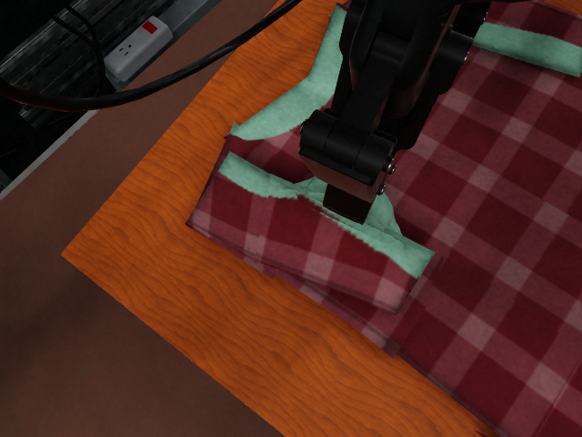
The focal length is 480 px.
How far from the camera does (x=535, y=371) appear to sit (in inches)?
9.53

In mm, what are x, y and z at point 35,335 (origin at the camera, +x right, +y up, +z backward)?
(-207, -94, -387)

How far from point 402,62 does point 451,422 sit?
0.19 metres

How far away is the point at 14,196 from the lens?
0.44 meters

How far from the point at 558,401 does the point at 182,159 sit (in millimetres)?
255

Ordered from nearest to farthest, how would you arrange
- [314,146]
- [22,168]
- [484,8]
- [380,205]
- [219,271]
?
[314,146] → [484,8] → [380,205] → [219,271] → [22,168]

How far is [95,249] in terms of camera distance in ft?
0.99

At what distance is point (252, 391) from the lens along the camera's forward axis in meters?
0.26

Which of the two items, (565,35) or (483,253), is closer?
(483,253)

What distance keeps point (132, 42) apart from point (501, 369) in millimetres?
696

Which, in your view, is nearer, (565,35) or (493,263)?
(493,263)

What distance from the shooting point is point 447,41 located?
0.14m

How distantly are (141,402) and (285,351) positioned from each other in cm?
15.7

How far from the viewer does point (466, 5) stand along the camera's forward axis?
15.9 cm

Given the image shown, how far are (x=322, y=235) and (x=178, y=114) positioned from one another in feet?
0.82

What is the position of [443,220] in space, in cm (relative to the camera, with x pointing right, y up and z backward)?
(8.8, -0.1, -27.6)

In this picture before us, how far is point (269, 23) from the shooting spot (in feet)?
0.73

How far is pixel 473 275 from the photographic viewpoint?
26.2cm

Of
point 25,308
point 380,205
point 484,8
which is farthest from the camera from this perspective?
point 25,308

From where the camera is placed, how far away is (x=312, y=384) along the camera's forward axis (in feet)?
0.84

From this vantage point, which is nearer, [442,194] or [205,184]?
[442,194]

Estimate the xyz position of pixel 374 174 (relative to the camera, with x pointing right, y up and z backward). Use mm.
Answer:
(23, 12, -132)

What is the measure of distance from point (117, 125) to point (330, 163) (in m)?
0.37
